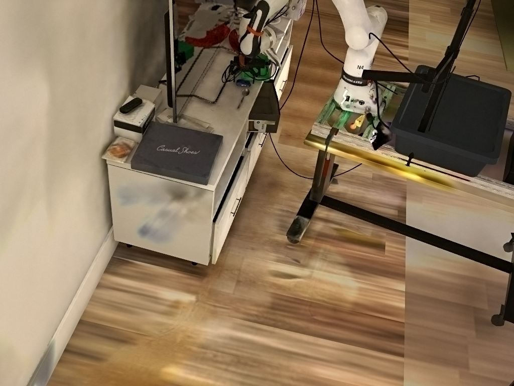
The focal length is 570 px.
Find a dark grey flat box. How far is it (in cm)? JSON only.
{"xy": [199, 150], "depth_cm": 230.1}
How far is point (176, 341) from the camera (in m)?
2.406
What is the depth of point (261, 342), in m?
2.445
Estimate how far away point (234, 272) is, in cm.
269.8
